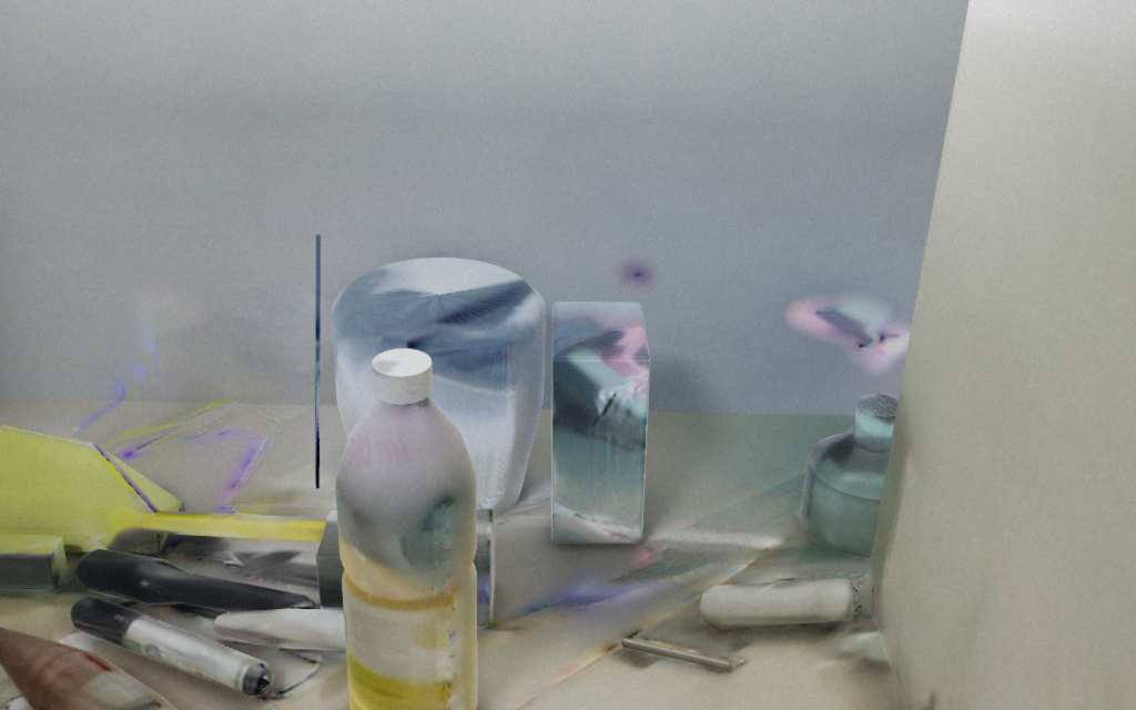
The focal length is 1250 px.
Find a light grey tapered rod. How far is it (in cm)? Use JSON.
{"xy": [249, 625], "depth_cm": 78.1}
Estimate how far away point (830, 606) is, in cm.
81.4
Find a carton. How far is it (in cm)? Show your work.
Location: (611, 513)
Edges: (600, 301), (600, 543)
Size in the image = 543 - 301 = 242 px
Real size ≈ 17.2 cm
Depth = focal length * real size / size in the image = 1250 * 17.2 / 242 = 88.8 cm
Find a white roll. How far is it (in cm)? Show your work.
Location: (807, 597)
Edges: (699, 608), (861, 597)
Size in the image = sqrt((861 - 699)^2 + (608 - 597)^2) = 162 px
Real size ≈ 10.7 cm
Depth = focal length * real size / size in the image = 1250 * 10.7 / 162 = 82.6 cm
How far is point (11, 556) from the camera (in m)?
0.823
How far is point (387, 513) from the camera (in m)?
0.636
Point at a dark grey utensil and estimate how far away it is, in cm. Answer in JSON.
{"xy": [142, 572], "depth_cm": 81.1}
